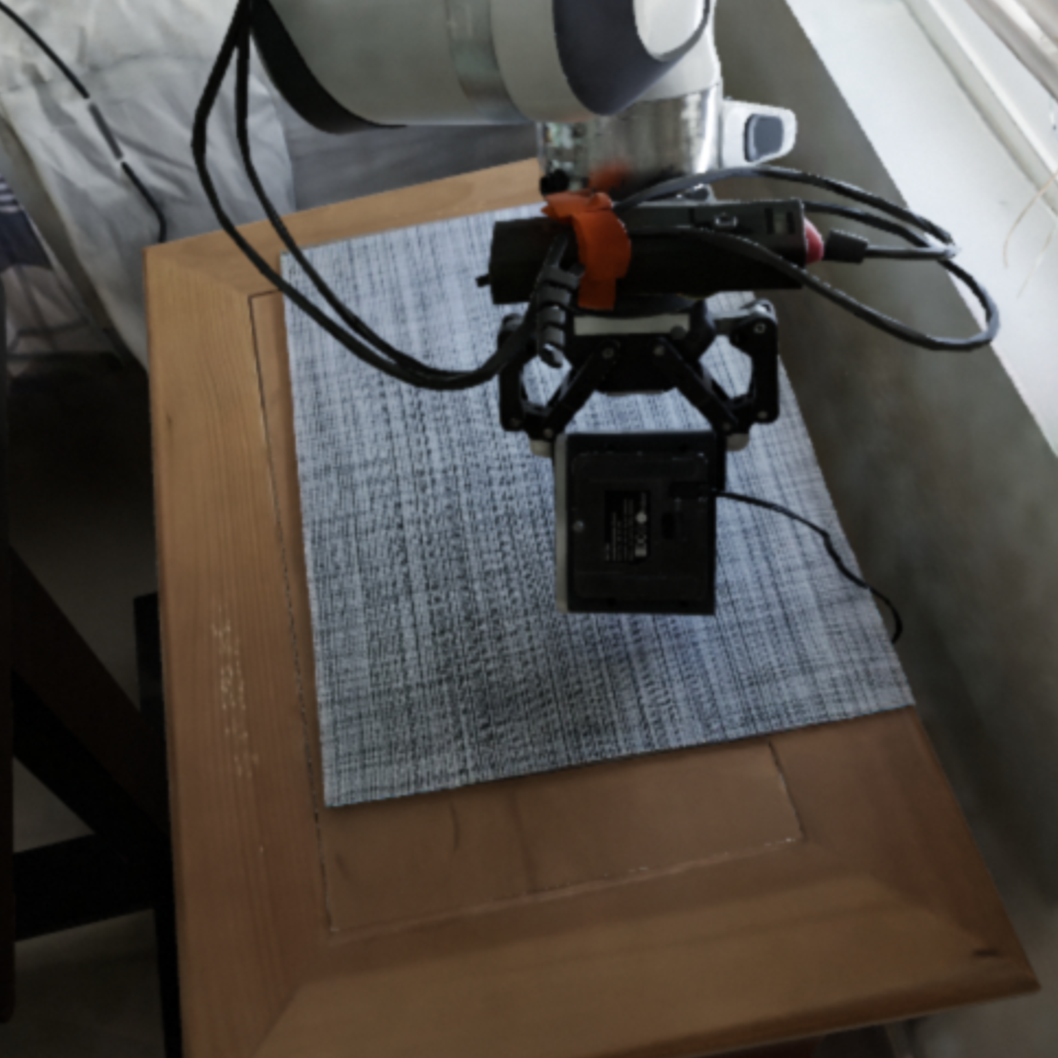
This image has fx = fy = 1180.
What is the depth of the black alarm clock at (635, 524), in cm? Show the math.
Physical span ≈ 9.8 cm
Opposite edges: (635, 429), (635, 613)
Apparent span = 613 − 429 = 184 px
Depth = focal length × physical span / apparent span = 1180 × 9.8 / 184 = 62.8 cm
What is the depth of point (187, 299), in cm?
91.3
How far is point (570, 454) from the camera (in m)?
0.633
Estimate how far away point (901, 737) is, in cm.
64.0
